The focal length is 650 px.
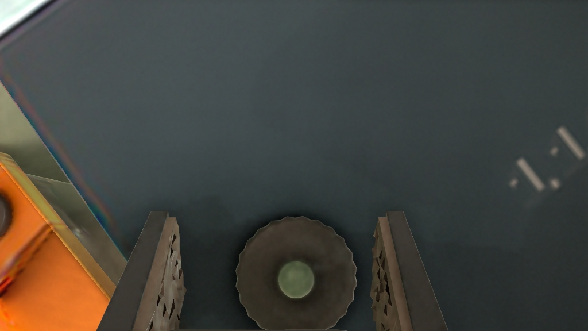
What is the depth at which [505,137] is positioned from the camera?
200 mm

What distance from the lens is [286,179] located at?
19.9 centimetres

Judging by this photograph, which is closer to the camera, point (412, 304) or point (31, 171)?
point (412, 304)

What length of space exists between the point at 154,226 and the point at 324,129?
7.0 centimetres

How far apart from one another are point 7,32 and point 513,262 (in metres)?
0.17

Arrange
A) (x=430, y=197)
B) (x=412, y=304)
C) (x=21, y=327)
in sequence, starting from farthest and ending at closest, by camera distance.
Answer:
(x=21, y=327) > (x=430, y=197) > (x=412, y=304)

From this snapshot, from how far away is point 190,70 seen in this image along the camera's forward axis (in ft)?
0.67

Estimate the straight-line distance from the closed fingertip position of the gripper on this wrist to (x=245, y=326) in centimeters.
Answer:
4.3

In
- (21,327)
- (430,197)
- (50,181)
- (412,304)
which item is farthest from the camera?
(50,181)

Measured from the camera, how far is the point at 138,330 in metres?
0.12

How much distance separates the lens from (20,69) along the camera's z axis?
203 millimetres

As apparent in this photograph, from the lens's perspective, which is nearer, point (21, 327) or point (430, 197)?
point (430, 197)

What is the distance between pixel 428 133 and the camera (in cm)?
20.1

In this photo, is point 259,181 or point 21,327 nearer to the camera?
point 259,181

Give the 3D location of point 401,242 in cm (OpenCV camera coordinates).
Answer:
(2.4, 1.7, 14.4)

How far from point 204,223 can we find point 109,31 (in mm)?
67

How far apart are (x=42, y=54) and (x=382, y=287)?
13.0cm

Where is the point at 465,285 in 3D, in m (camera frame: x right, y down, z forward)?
(0.051, 0.036, 0.196)

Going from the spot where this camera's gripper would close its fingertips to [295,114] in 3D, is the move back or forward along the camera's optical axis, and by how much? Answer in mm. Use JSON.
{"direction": "forward", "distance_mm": 40}

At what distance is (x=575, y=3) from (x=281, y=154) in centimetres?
10.4

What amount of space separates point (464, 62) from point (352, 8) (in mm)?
39

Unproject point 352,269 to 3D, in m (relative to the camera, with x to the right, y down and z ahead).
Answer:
(0.017, 0.030, 0.187)

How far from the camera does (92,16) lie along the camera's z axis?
205 millimetres

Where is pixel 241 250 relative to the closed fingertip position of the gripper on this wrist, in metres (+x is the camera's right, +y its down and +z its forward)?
(-0.012, 0.003, 0.036)

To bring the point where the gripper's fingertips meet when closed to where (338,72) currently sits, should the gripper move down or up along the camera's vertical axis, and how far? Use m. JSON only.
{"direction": "up", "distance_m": 0.052}

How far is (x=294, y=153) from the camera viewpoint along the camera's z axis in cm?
20.0

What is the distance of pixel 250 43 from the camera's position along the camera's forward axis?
0.20 meters
